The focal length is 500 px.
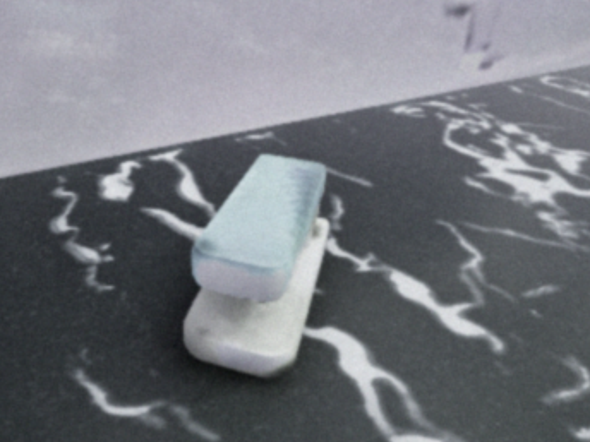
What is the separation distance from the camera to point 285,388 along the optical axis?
0.376 ft

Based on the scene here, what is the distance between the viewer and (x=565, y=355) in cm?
13.6

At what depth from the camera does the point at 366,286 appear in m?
0.149

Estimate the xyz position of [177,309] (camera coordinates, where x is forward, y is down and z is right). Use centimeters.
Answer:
(13.1, 2.4, -3.2)

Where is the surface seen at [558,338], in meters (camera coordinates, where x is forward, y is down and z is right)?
(0.141, 0.030, 0.066)

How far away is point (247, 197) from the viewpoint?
121 millimetres

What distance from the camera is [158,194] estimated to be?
0.180 metres

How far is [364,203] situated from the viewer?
0.190 meters

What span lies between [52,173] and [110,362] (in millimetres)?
103

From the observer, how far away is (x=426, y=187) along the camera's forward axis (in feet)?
0.671

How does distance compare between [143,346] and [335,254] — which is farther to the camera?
[335,254]

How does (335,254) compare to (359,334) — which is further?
(335,254)

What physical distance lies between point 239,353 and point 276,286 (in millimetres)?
23

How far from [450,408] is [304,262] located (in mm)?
49

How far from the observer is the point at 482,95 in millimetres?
307

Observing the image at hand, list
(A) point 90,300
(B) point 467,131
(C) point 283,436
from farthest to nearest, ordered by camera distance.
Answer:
(B) point 467,131
(A) point 90,300
(C) point 283,436

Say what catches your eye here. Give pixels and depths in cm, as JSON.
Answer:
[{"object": "small stapler", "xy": [270, 290], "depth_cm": 9.9}]
